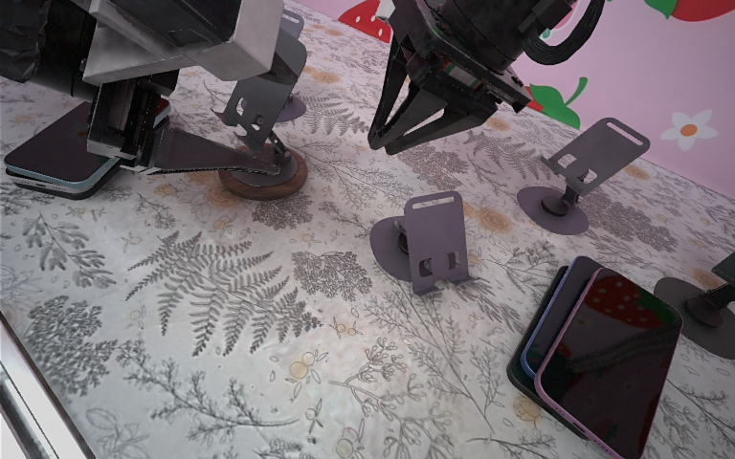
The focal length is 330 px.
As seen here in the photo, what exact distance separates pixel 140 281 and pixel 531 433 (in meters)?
0.309

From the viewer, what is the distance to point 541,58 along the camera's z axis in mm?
177

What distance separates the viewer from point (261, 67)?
0.128 m

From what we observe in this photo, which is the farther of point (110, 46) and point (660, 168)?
point (660, 168)

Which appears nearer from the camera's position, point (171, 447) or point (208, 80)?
point (171, 447)

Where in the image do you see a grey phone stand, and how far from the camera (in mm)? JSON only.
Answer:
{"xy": [552, 208], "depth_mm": 396}

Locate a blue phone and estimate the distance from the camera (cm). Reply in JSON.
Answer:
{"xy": [572, 278], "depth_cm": 30.5}

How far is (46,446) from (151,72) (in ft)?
0.716

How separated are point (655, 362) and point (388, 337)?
200 mm

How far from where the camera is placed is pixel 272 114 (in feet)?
0.970

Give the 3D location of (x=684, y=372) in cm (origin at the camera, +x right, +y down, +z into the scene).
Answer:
(26.9, 12.2, 28.4)

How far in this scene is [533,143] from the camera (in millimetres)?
515

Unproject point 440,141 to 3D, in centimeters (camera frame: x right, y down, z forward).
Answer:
(10.4, -12.6, 47.6)

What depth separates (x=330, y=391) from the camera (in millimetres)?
229

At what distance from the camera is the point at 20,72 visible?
0.378 ft

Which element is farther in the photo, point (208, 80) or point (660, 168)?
point (660, 168)

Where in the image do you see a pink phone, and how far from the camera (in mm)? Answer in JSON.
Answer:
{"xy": [614, 392], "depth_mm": 233}

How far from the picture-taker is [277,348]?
242mm

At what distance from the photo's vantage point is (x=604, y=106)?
0.572 meters

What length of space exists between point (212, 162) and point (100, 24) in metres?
0.072
